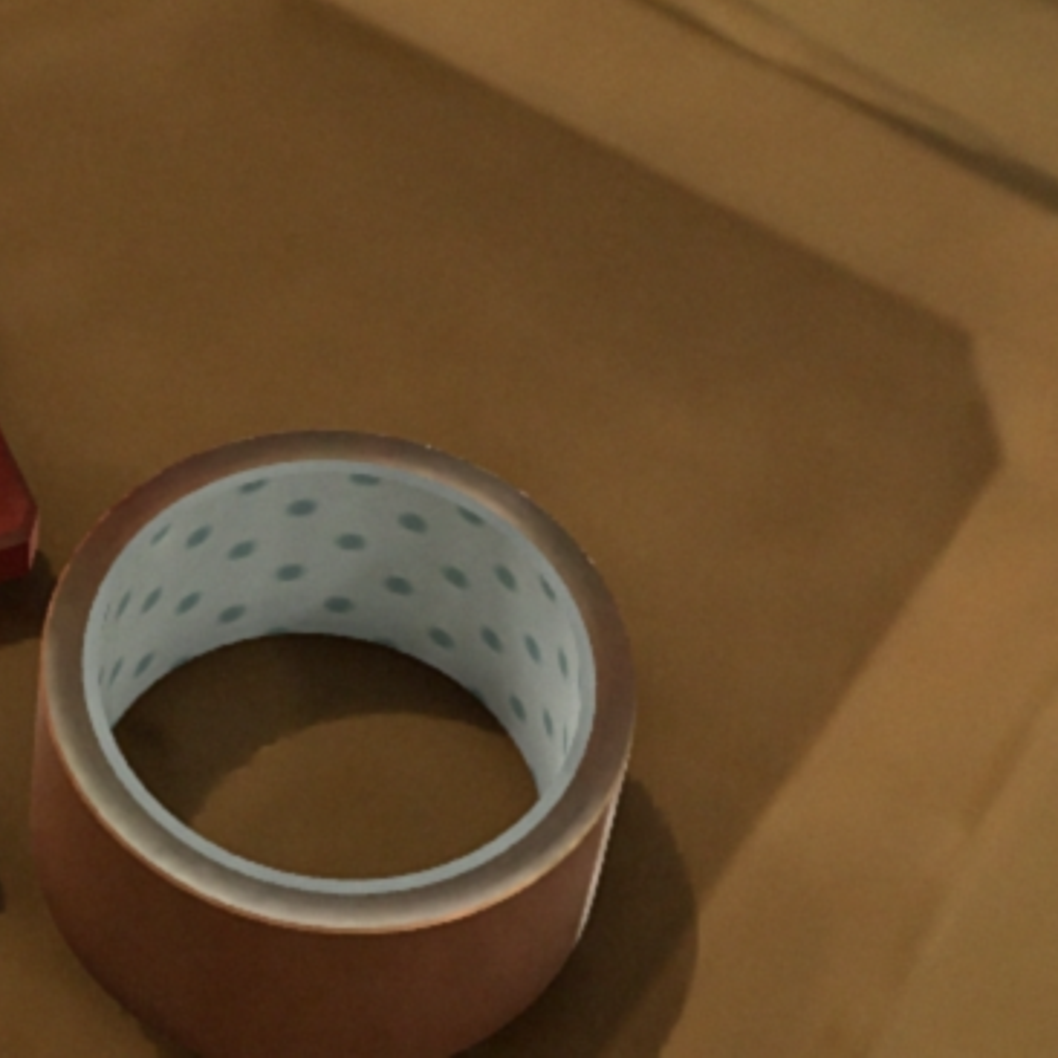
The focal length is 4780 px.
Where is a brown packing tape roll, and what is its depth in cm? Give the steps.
Pixel: (565, 680)
Edge pixels: (34, 744), (632, 744)
Apparent span = 632 − 34 = 598 px
True span ≈ 10.0 cm
Depth = focal length × true span ÷ apparent span = 4780 × 10.0 ÷ 598 = 79.9 cm
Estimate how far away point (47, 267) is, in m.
0.917
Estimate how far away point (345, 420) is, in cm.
90.0
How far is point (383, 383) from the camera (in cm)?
90.6
